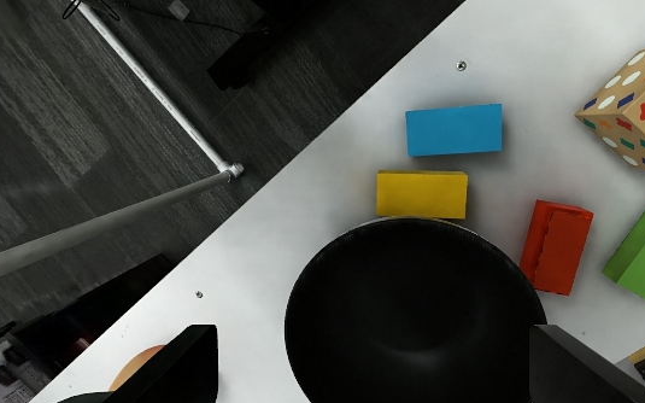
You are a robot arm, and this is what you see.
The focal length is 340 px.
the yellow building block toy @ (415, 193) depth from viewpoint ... 24.5 centimetres
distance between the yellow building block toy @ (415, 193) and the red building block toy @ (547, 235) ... 9.7 centimetres
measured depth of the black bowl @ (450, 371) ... 27.9 centimetres
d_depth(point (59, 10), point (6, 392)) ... 43.7 centimetres
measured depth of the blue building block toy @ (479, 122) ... 22.4 centimetres
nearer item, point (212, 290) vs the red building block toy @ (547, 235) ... The red building block toy @ (547, 235)
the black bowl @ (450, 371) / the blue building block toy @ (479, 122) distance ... 19.9 centimetres
